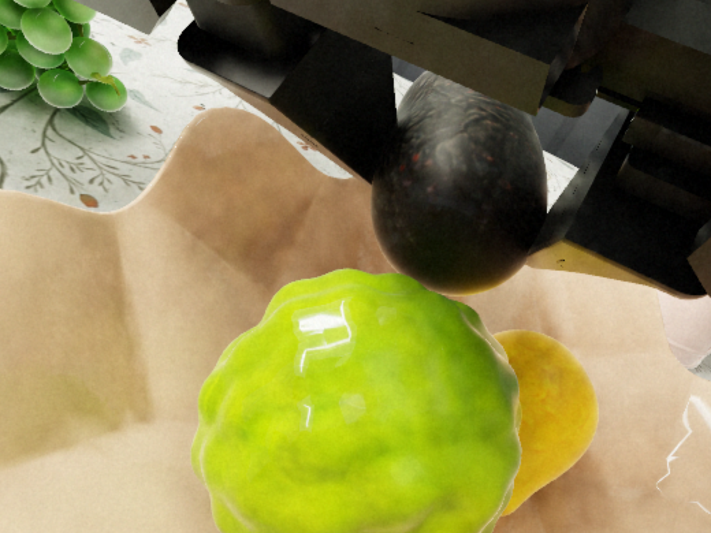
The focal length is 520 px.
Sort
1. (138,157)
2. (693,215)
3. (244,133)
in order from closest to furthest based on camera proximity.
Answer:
(693,215)
(244,133)
(138,157)

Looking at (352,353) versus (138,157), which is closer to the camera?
(352,353)

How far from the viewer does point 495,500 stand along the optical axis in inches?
3.92

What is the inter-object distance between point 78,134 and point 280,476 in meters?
0.231

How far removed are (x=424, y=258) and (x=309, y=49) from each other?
59 millimetres

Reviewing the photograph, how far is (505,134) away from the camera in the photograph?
142 millimetres

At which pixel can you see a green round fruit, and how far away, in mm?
(322, 413), 96 mm

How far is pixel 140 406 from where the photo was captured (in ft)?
0.426

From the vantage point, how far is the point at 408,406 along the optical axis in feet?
0.321

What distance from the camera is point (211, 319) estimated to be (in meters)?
0.157

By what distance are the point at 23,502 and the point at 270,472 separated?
0.038 meters

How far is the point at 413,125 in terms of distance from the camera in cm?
15.1

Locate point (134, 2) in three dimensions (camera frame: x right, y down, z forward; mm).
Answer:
(-43, -53, 113)

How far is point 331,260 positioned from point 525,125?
0.088m

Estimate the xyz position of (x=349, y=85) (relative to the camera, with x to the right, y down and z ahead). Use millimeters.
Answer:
(-1, -47, 138)

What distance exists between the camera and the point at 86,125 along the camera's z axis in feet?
0.911

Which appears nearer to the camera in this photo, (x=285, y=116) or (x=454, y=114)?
(x=285, y=116)

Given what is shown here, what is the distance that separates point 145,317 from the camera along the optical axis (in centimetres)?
14.0
